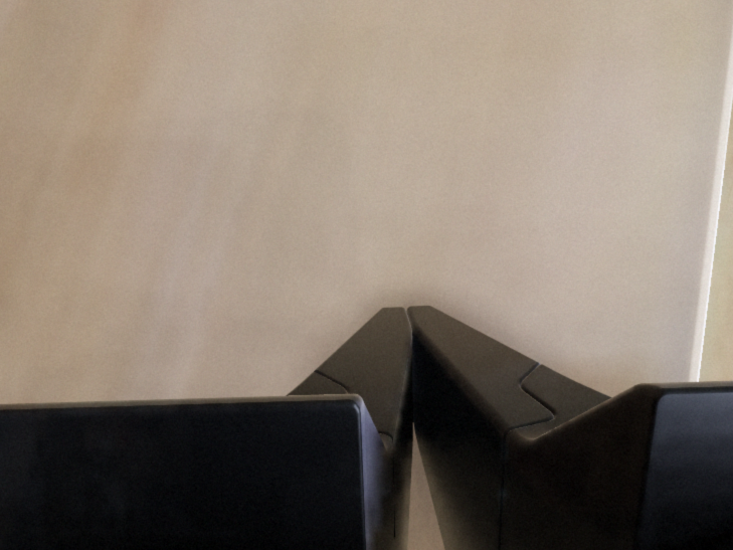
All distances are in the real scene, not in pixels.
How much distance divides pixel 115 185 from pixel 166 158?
0.57 inches

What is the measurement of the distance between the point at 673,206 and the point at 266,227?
76mm

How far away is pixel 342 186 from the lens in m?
0.127

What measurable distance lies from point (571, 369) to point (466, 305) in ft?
0.068

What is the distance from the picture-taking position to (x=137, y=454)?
33 mm

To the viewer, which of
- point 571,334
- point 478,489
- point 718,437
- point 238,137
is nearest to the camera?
point 718,437

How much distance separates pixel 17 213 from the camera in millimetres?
152

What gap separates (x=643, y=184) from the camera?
0.110 m

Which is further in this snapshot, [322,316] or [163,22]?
[163,22]

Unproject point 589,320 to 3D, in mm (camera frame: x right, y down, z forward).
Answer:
(37, 8, 106)

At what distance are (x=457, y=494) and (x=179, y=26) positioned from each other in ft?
0.430

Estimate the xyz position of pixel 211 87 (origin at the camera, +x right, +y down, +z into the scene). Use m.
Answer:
(-0.036, -0.044, 0.144)

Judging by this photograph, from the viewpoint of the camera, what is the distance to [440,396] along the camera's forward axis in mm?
78

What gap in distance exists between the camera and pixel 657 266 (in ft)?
0.345

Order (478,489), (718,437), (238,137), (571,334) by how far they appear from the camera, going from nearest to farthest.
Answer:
(718,437) < (478,489) < (571,334) < (238,137)

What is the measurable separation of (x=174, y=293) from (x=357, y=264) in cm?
4.1

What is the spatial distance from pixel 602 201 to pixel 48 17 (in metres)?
0.154

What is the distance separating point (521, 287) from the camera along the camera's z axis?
111mm

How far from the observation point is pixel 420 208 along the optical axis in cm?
12.1

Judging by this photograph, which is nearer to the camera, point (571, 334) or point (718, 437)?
point (718, 437)

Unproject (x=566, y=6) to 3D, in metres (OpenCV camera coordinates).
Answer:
(0.039, -0.053, 0.123)

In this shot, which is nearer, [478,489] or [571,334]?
[478,489]

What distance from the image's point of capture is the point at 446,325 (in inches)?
3.59
